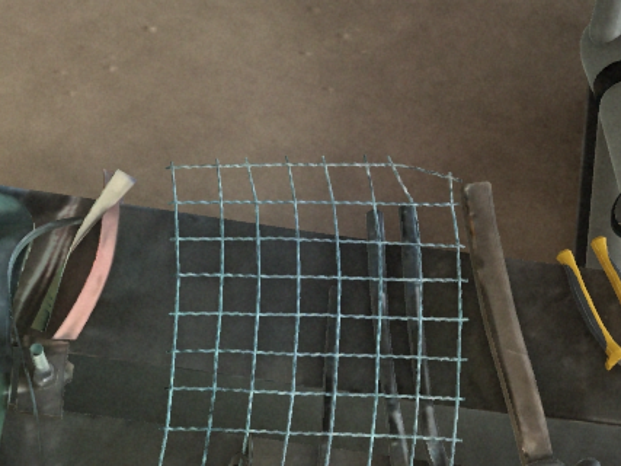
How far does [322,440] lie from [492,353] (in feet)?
0.642

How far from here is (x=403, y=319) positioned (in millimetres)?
2398

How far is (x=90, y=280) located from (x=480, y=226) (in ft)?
1.321

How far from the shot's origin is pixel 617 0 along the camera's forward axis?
2.171m

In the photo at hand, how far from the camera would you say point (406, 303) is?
241.6cm

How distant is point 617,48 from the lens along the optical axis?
2157 mm

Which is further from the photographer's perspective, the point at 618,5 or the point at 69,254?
the point at 69,254

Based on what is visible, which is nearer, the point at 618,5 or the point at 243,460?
the point at 618,5

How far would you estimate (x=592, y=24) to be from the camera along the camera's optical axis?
2.171m

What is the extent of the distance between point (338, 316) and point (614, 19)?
0.438 m

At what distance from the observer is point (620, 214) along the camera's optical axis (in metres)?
2.044

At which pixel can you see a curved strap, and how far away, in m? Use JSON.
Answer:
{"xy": [109, 204], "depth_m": 2.407}

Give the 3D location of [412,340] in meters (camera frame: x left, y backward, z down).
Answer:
(-0.103, -2.402, 0.108)

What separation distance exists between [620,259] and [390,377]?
901 millimetres

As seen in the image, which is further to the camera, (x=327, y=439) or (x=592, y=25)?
(x=327, y=439)

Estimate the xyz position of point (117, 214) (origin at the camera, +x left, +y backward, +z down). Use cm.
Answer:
(19.8, -243.4, -1.9)

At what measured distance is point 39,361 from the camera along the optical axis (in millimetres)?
2304

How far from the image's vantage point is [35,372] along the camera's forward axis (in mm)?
2336
